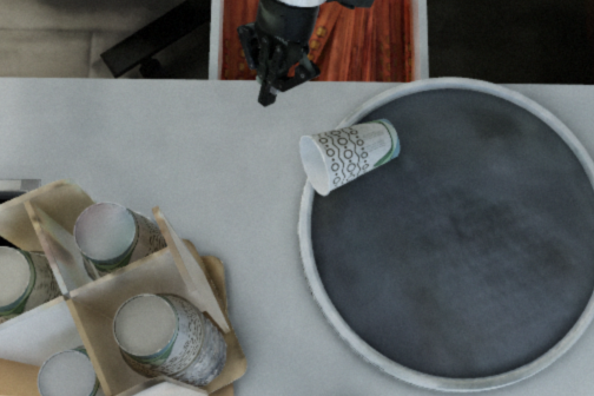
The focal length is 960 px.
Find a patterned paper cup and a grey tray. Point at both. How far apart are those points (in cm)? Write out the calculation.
Patterned paper cup: pixel (367, 140), depth ≈ 134.1 cm
Grey tray: pixel (489, 289), depth ≈ 137.8 cm
Gap in the image plane ≈ 27.4 cm
Depth gap = 137.8 − 134.1 = 3.7 cm
Total distance = √(gap in the image plane² + depth gap²) = √(27.4² + 3.7²) = 27.6 cm
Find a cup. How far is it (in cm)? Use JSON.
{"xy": [172, 324], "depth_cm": 91.4}
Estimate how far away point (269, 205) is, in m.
1.402
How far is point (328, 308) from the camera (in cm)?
133.5
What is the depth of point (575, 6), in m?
2.504
